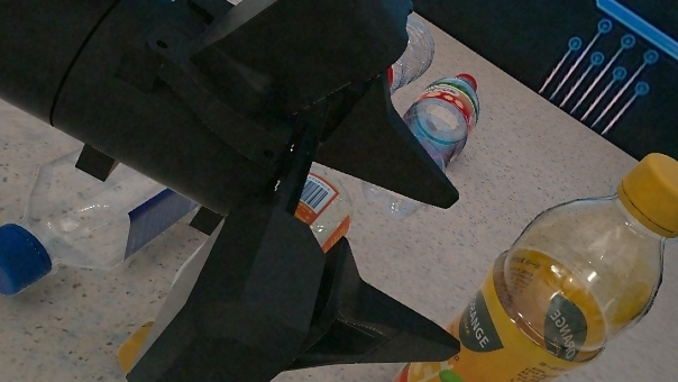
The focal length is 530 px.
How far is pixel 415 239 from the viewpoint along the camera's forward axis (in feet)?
1.374

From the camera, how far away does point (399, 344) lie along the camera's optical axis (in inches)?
7.14

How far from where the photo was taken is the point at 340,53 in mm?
149

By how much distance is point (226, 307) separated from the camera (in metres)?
0.124

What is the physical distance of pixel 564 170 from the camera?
1.981 ft

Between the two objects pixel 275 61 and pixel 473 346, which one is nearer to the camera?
pixel 275 61

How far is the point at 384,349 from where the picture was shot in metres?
0.184

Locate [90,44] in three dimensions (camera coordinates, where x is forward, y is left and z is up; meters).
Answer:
(0.165, 0.070, 0.042)

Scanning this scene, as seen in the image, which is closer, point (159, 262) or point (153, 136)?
point (153, 136)

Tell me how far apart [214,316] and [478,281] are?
1.055ft

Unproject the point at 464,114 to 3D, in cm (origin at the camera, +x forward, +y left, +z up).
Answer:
(47.3, -11.6, 7.0)

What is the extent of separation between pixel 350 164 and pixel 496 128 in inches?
15.67

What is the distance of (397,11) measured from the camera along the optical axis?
158 mm

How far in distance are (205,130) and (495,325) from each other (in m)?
0.143

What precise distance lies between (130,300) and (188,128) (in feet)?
0.535

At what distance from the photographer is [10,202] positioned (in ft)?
1.051

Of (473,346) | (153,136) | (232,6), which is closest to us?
(153,136)
